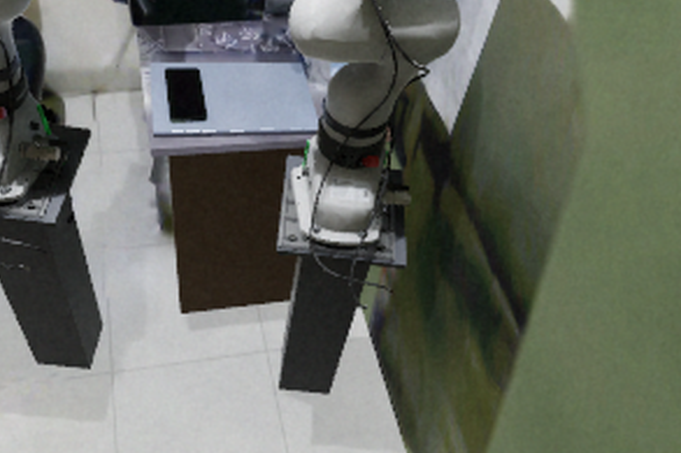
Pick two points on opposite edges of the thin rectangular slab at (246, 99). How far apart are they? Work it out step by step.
Real span ≈ 32.6 cm
Edges: (151, 99), (311, 99)
Span in pixels = 311 - 151 = 160 px
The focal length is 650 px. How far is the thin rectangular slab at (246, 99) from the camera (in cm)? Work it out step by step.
Distance from the camera = focal length · real span / span in pixels = 650 · 32.6 / 160 = 132.4 cm
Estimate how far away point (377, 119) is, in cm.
104.4
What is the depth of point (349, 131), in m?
1.054
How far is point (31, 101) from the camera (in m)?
1.111
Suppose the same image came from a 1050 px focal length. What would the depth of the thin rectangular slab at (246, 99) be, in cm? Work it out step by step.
Distance from the camera = focal length · real span / span in pixels = 1050 · 32.6 / 160 = 213.9 cm
